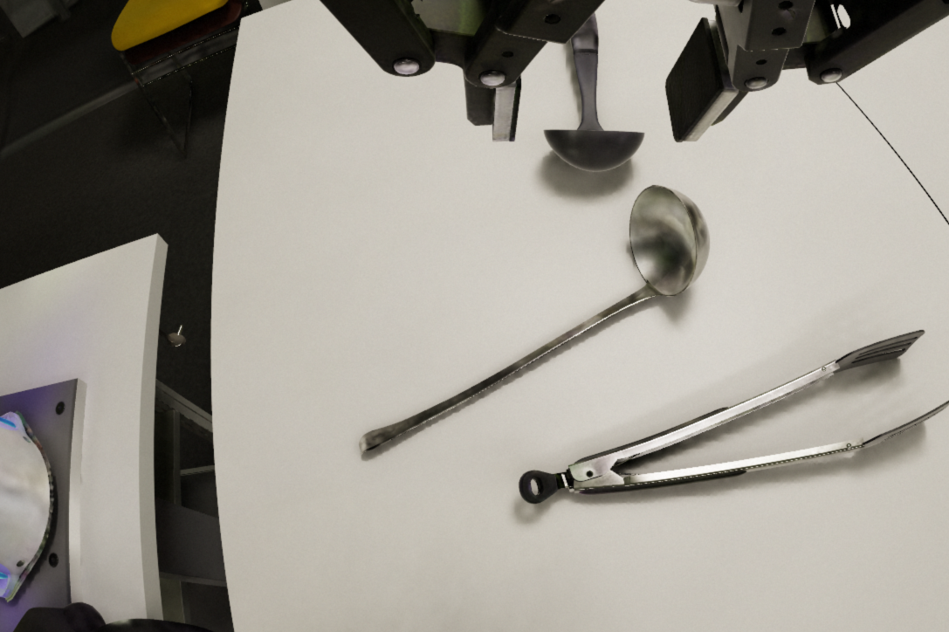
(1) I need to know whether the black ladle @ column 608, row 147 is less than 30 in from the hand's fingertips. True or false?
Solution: true
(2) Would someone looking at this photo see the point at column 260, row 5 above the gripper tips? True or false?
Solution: true
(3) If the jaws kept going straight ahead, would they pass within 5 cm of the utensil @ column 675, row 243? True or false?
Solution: false
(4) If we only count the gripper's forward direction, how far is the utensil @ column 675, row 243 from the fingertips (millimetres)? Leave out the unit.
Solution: 303
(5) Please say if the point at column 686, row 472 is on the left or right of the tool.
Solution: right
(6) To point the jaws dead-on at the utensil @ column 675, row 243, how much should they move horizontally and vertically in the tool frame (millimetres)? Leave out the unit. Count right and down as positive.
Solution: 128, -23
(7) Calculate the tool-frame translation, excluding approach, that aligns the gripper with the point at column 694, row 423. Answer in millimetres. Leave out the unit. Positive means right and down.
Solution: 116, 123
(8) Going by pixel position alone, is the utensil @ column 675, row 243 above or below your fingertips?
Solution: below
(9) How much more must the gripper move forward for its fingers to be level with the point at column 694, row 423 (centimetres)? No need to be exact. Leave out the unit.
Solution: 24
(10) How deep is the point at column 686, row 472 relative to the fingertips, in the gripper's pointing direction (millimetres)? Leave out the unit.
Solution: 226
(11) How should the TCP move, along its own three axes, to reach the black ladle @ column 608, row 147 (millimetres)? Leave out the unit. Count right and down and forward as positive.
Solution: 72, -110, 300
